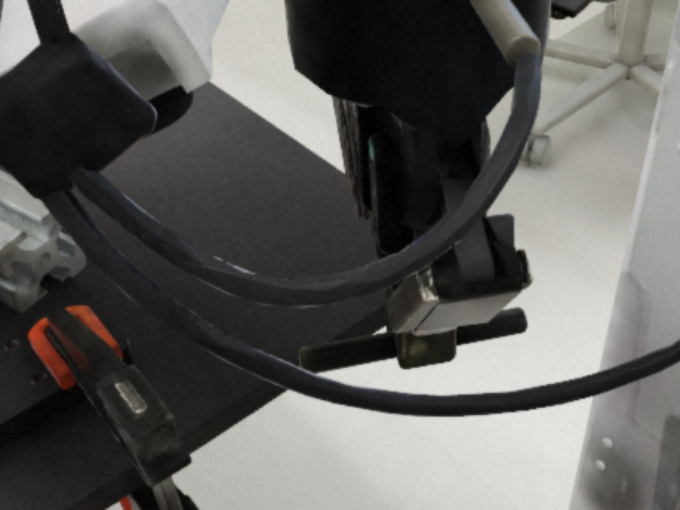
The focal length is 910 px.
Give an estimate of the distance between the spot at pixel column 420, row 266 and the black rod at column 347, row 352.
Roughly 18.9 centimetres.
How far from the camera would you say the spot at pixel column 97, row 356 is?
It's about 34.7 centimetres away.
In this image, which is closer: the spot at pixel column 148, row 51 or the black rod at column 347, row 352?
The spot at pixel column 148, row 51 is closer to the camera.
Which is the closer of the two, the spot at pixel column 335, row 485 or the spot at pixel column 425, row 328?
the spot at pixel column 425, row 328
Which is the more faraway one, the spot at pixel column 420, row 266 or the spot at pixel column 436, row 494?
The spot at pixel column 436, row 494 is more distant.
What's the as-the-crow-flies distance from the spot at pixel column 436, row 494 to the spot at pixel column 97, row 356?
Best guess: 94.6 centimetres.
